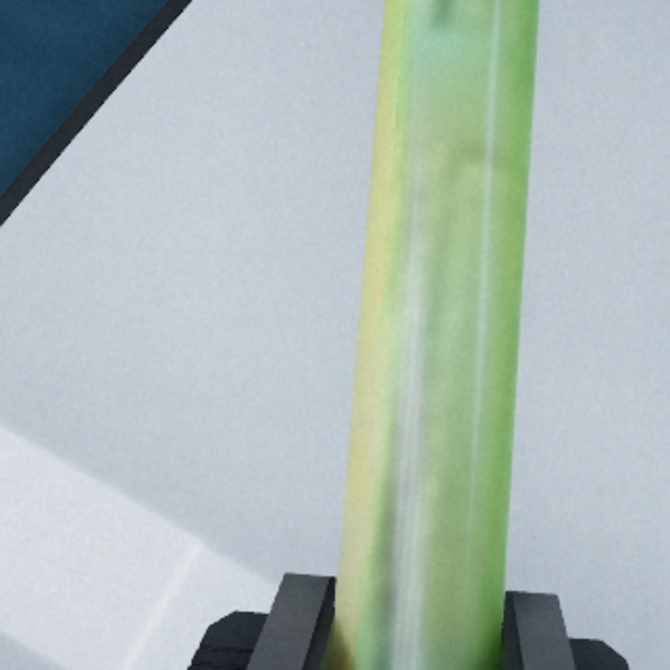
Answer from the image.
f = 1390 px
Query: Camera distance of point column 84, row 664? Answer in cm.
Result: Looks like 23.9cm.
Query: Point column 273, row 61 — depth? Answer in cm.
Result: The camera is 26.6cm from point column 273, row 61.
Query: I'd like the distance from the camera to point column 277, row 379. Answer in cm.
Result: 25.0cm, roughly.
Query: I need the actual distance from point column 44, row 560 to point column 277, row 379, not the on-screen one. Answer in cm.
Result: Straight line: 5.2cm.
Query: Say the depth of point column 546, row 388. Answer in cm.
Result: Maybe 24.7cm.
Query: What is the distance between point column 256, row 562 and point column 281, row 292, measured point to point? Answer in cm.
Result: Just about 4.9cm.
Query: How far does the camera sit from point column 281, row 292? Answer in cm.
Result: Looks like 25.4cm.
